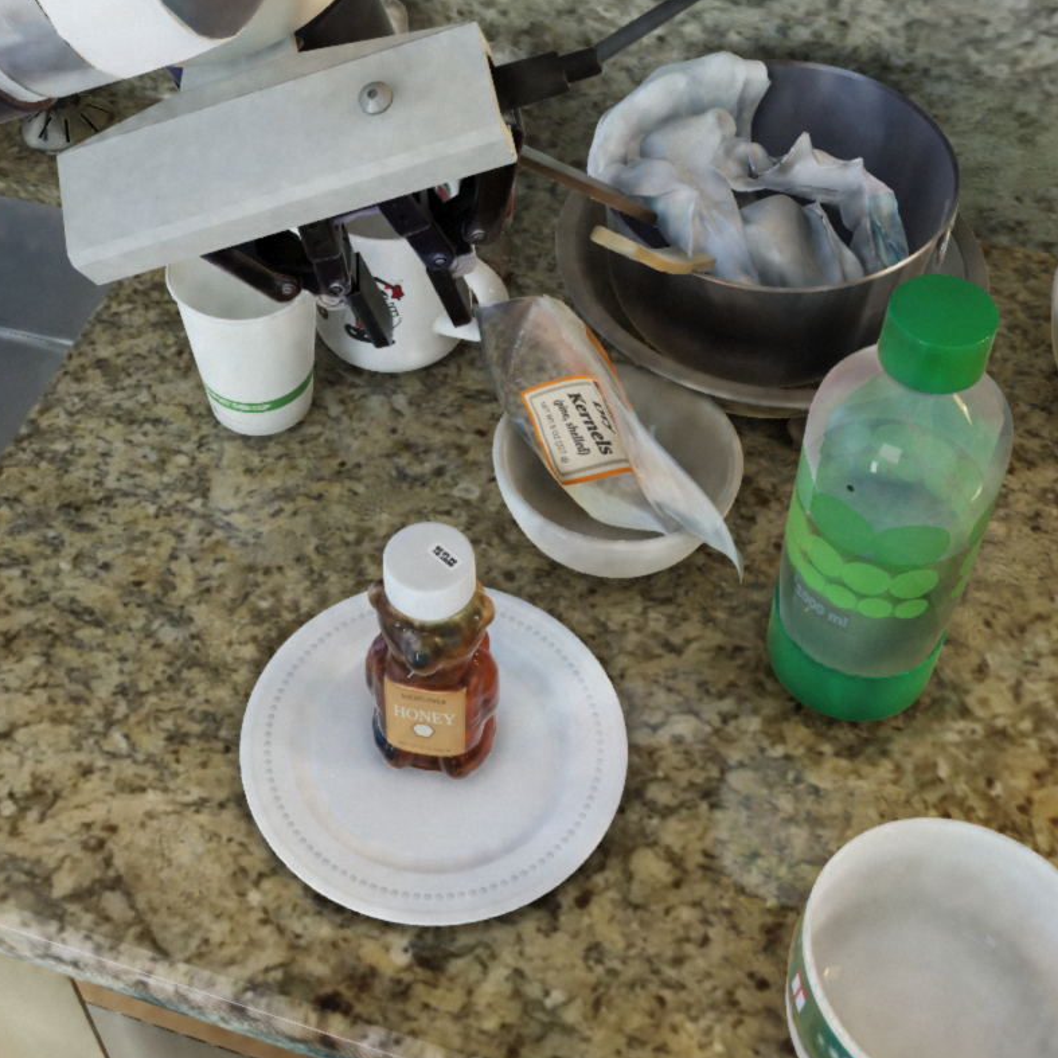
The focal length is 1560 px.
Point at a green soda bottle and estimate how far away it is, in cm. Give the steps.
Pixel: (885, 628)
Edges: (788, 512), (974, 561)
Size in pixels = √((974 - 788)² + (561 - 512)²) = 192 px
Physical size ≈ 8.2 cm
Depth = focal length · physical size / size in pixels = 1560 · 8.2 / 192 = 66.6 cm
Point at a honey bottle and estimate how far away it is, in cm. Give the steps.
Pixel: (410, 672)
Edges: (365, 678), (499, 680)
Size in pixels = √((499 - 365)² + (680 - 678)²) = 134 px
Physical size ≈ 6.3 cm
Depth = focal length · physical size / size in pixels = 1560 · 6.3 / 134 = 73.3 cm
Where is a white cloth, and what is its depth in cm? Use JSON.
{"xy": [707, 192], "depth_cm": 88.7}
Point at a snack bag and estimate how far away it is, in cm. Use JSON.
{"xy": [545, 386], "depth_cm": 81.5}
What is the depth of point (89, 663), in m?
0.817
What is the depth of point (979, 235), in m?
1.008
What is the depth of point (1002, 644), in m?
0.800
